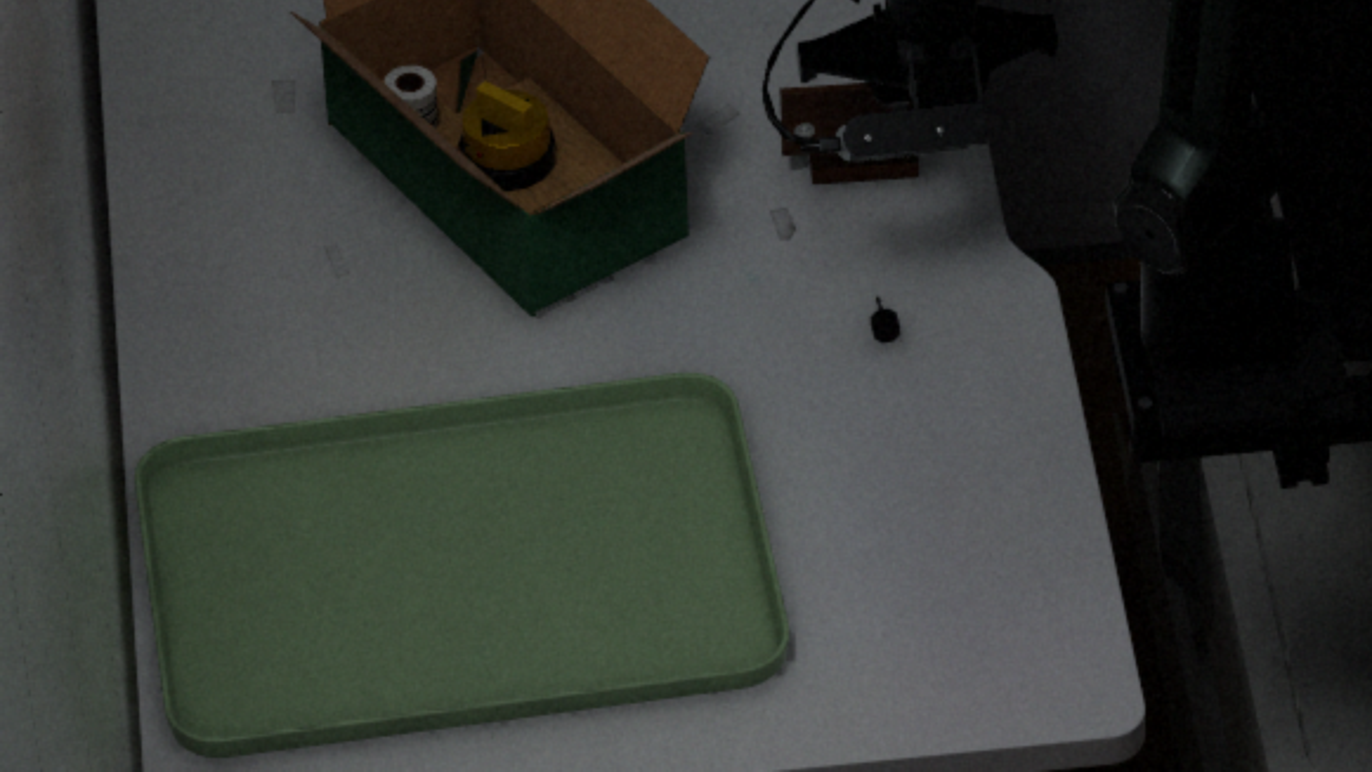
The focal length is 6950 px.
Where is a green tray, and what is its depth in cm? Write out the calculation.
Position in the image: (667, 546)
Opposite edges: (151, 604), (765, 522)
Apparent size = √((765 - 151)² + (604 - 522)²) = 619 px
Real size ≈ 37.9 cm
Distance from the camera = focal length · real size / apparent size = 6950 · 37.9 / 619 = 425.5 cm
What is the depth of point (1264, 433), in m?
4.306
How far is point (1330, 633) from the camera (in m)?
4.761
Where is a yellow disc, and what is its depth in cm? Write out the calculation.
Position in the image: (518, 121)
Opposite edges: (463, 117), (550, 141)
Apparent size = √((550 - 463)² + (141 - 117)²) = 90 px
Real size ≈ 5.8 cm
Distance from the camera = focal length · real size / apparent size = 6950 · 5.8 / 90 = 447.9 cm
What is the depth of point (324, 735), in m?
4.138
